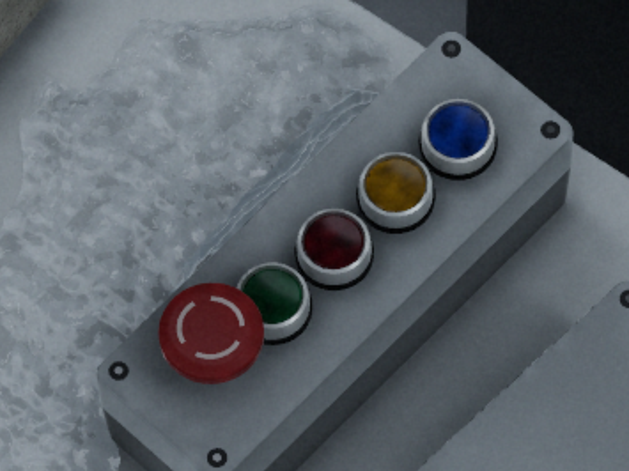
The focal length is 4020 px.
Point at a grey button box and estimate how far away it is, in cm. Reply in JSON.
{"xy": [293, 293], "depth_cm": 156.3}
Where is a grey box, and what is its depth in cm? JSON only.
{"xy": [626, 431], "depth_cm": 154.5}
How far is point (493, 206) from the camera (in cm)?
158.6
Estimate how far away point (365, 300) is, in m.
1.574
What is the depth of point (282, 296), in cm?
156.3
